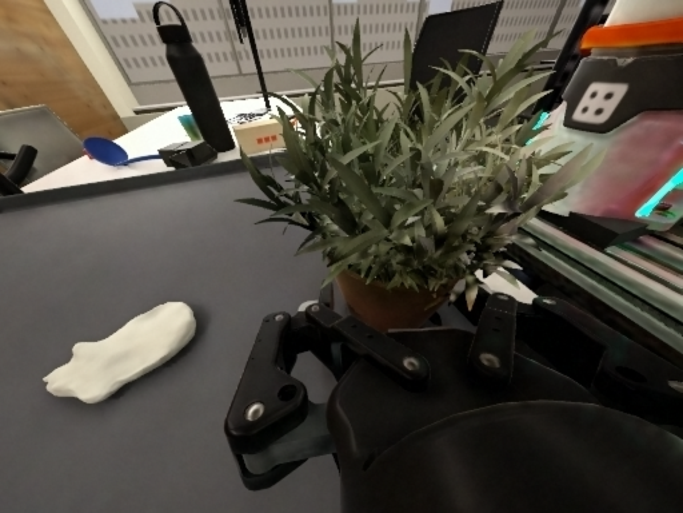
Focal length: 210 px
Guess how far the surface at x=135, y=337 is from the lens. [cm]
15.4 centimetres
Give the 3D distance separating the black flask seen at x=210, y=118 and the potted plant seen at x=420, y=233. [cm]
67.3 centimetres
how far away is the potted plant seen at x=420, y=233 from the camera in this shot
[cm]
7.0 centimetres
Out of the surface at x=248, y=235 and the black flask seen at x=210, y=118, which one is the farther away?
The black flask seen at x=210, y=118
Range to the surface at x=623, y=54 in cm?
18.5 centimetres
Which lies at a shorter distance from the camera: the surface at x=427, y=303 or the surface at x=616, y=115?
The surface at x=427, y=303
What is the depth value of the surface at x=622, y=22 in cm?
18.3 centimetres
Could you work out the distance between the surface at x=427, y=303 and the surface at x=248, y=235 in cm?
23.2 centimetres
